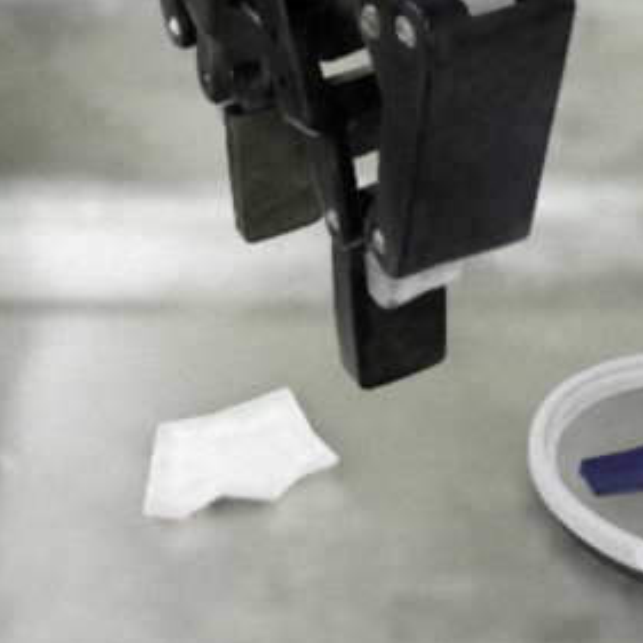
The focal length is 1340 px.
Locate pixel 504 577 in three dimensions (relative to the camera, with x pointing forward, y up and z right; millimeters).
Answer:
(365, -66, 47)

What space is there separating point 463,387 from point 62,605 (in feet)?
0.469

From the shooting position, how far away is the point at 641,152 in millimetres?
464

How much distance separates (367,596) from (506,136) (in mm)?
171

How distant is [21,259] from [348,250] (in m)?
0.233

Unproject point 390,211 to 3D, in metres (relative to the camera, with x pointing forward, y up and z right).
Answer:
(0.232, 0.019, 0.012)

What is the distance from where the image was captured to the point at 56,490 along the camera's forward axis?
15.30 inches

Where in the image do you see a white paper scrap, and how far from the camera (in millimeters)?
[216,451], 397 millimeters

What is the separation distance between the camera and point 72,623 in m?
0.351

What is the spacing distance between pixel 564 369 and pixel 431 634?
0.117m

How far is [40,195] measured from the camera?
18.43 inches

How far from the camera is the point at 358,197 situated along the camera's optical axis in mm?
253

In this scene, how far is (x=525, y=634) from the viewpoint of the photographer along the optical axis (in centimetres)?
34.9

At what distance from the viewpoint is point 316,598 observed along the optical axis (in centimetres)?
35.7

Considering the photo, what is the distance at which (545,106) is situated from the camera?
0.221 metres
